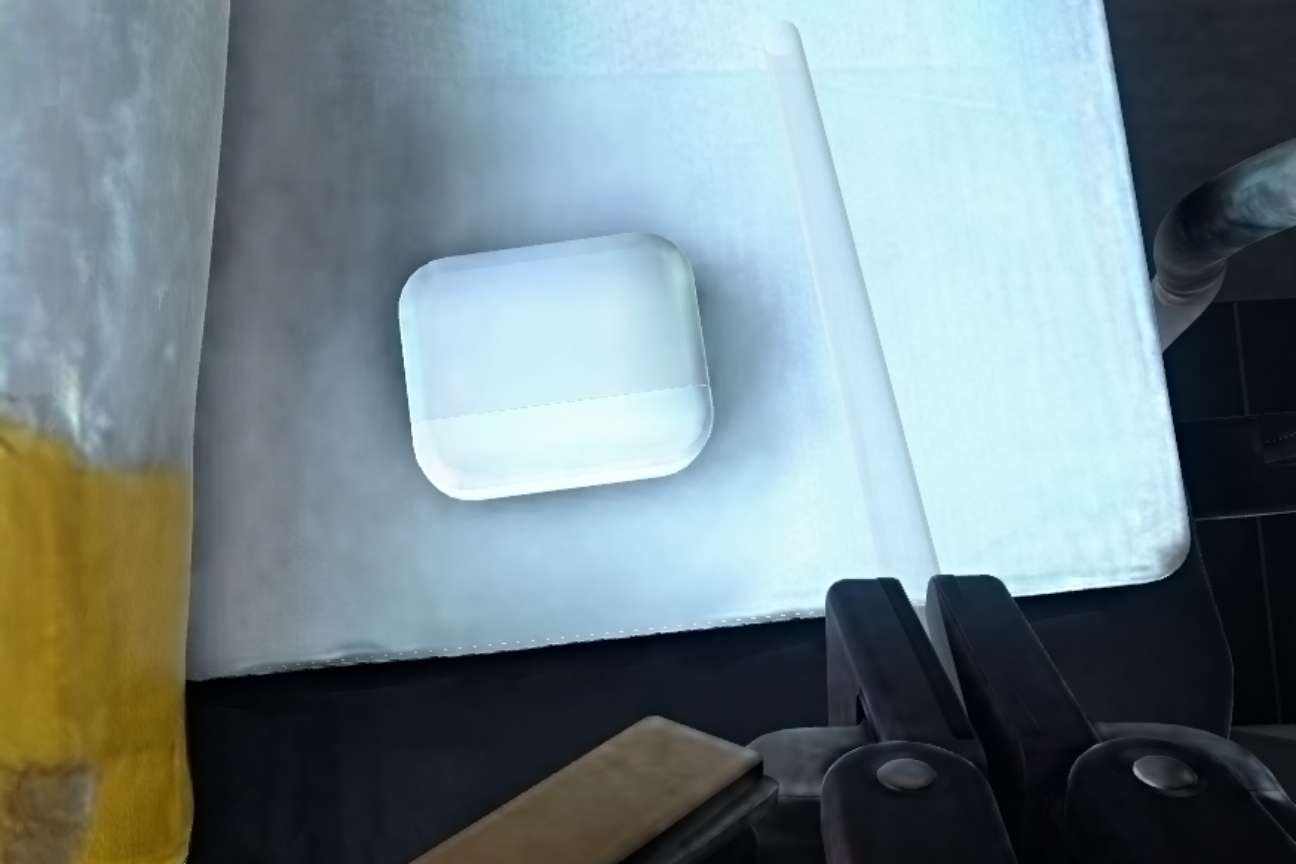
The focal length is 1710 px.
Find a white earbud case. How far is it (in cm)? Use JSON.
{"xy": [564, 392], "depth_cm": 29.8}
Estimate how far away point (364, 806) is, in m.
0.307
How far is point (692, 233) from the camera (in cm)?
32.4
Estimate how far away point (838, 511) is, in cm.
31.3
